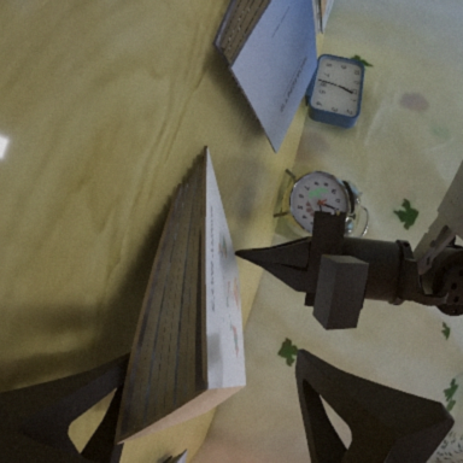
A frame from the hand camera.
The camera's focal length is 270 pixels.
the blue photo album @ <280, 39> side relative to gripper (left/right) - right
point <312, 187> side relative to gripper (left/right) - right
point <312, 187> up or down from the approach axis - up
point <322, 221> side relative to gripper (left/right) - right
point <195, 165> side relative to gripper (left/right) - left
